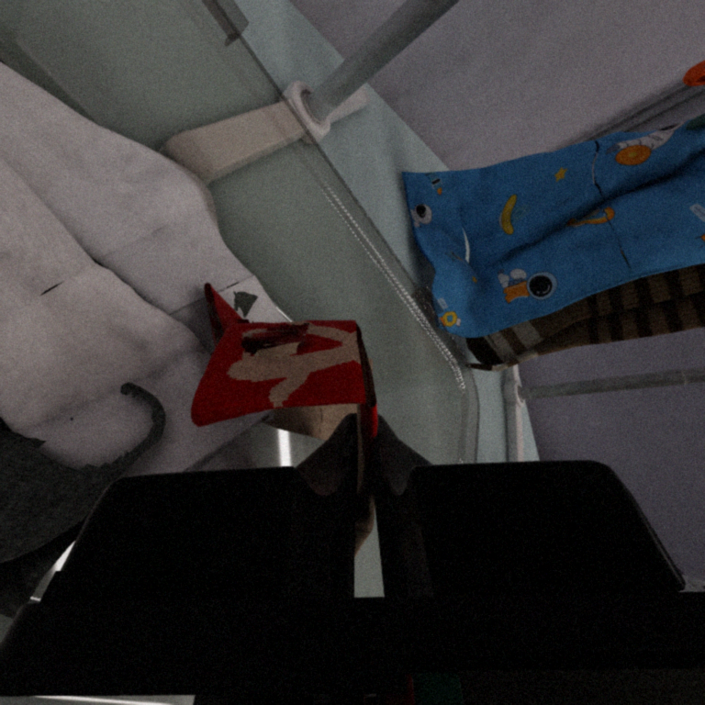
**Question:** Is the brown striped cloth at (595, 330) in excess of 30 centimetres from the lens? True or false?
**Answer:** True.

**Question:** What's the camera-distance offset of the blue printed cloth at (557, 217) beyond the spot at (81, 198)? (Unit: centimeters)
**Answer:** 24.8 centimetres.

**Question:** Which of the two, the spot at (153, 220) or the spot at (488, 570), is further from the camera?
**Answer:** The spot at (153, 220).

**Question:** For this image, determine the depth of the spot at (535, 230). (Unit: centimeters)
**Answer:** 43.5 centimetres.

